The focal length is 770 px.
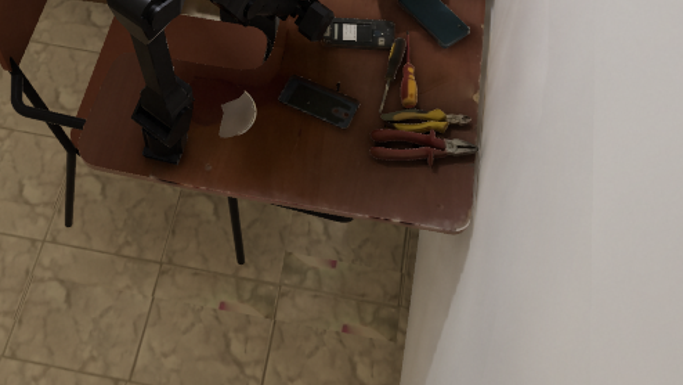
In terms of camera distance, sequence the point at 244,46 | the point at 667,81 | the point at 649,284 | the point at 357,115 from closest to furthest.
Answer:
the point at 649,284, the point at 667,81, the point at 357,115, the point at 244,46

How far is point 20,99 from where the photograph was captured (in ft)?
4.562

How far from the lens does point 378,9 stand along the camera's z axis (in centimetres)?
154.8

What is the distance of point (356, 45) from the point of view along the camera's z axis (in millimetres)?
1491

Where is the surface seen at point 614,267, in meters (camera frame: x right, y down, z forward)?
(0.234, 0.065, 0.692)

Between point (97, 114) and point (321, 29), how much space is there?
1.419 feet

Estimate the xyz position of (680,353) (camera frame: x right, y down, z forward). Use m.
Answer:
(0.228, 0.109, 0.546)

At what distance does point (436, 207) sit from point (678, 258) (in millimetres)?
780

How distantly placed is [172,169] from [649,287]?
900 mm

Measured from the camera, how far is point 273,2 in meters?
1.303

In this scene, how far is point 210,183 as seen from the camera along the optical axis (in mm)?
1330

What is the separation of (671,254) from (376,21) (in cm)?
102.1

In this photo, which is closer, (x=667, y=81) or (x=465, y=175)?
(x=667, y=81)

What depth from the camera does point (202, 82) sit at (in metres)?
1.426

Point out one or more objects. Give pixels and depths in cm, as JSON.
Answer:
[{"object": "teal phone", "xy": [425, 0], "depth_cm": 155.5}, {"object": "yellow cutting pliers", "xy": [434, 117], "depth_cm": 142.2}]

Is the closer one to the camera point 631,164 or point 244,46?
point 631,164

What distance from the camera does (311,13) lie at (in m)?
1.359

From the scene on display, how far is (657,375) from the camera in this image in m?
0.573
